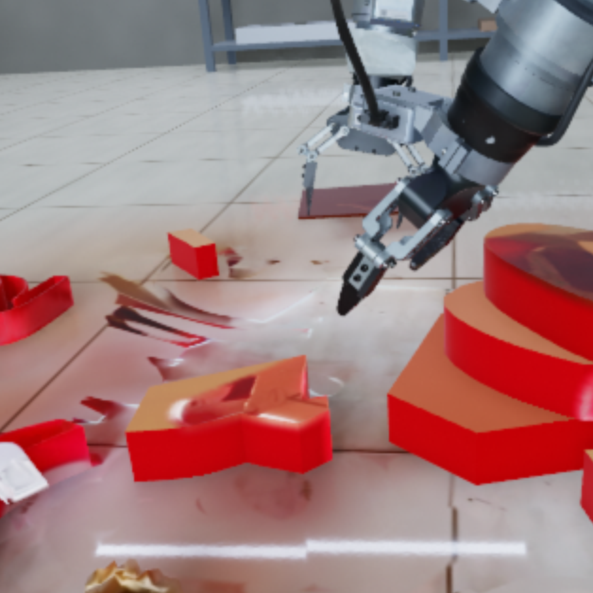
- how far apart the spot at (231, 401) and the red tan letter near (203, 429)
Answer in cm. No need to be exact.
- approximately 4 cm
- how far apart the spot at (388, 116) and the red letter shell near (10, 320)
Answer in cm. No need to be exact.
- approximately 58 cm
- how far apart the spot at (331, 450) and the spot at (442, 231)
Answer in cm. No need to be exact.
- approximately 20 cm
